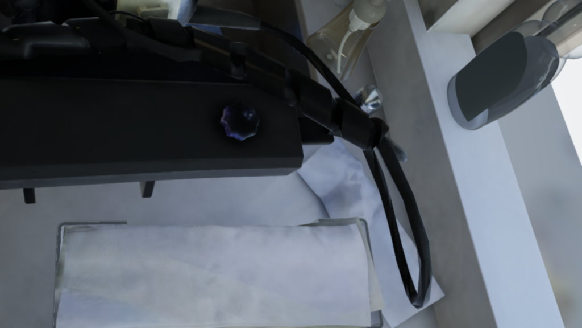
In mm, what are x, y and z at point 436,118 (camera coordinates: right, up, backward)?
(184, 57, -662)

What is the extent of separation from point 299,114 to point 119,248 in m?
0.46

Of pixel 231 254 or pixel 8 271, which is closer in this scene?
pixel 231 254

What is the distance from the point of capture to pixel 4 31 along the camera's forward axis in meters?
0.18

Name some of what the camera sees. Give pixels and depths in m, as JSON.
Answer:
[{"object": "clear dish soap bottle", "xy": [553, 42], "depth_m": 0.524}]

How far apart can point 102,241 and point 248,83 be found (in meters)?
0.23

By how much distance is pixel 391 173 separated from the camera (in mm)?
197

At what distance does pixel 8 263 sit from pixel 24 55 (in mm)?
411

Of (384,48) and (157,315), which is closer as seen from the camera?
(157,315)

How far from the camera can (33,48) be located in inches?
7.18

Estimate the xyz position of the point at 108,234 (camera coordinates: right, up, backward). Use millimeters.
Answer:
(-138, -53, -395)

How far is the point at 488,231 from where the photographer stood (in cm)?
62.4

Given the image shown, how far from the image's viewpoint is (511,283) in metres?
0.61

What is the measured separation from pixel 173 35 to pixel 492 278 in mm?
525

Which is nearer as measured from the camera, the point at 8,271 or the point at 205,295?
the point at 205,295

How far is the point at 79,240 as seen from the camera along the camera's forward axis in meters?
0.39

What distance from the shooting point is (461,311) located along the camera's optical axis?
0.63m

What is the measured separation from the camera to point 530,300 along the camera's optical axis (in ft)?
2.00
